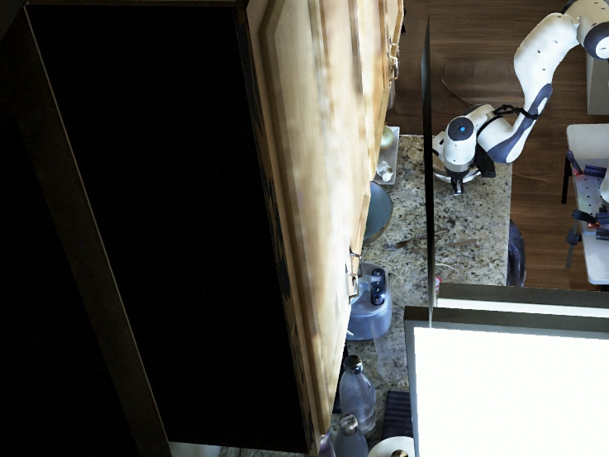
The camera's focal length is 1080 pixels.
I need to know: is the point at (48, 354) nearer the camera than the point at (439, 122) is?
Yes
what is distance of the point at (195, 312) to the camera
1.88m
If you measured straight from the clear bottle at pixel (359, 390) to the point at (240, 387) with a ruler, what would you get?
0.61m
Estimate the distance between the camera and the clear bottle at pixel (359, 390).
2.57m
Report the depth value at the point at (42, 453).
3.89m
